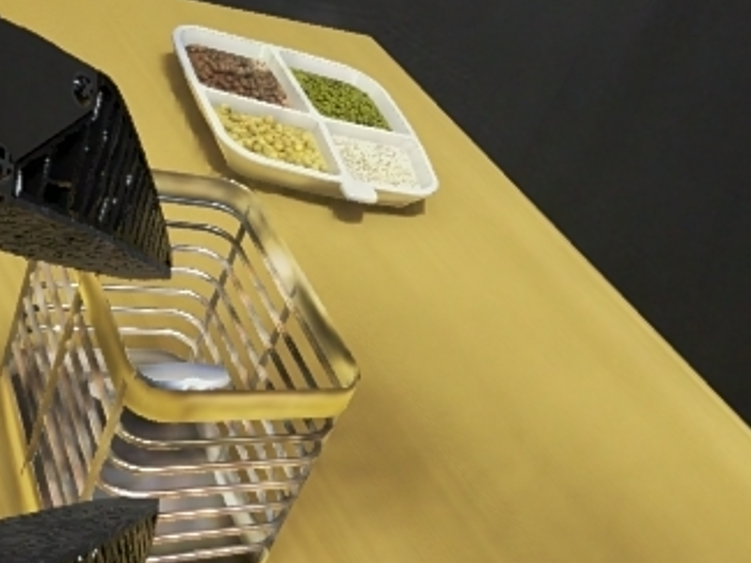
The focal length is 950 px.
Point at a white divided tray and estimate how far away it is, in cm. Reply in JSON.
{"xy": [290, 141], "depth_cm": 58.7}
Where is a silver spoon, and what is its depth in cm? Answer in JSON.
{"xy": [183, 370], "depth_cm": 20.2}
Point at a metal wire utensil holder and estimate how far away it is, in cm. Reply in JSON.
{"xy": [95, 462], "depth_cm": 26.2}
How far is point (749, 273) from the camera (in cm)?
117.6
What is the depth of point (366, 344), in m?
0.487
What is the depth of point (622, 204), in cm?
123.0
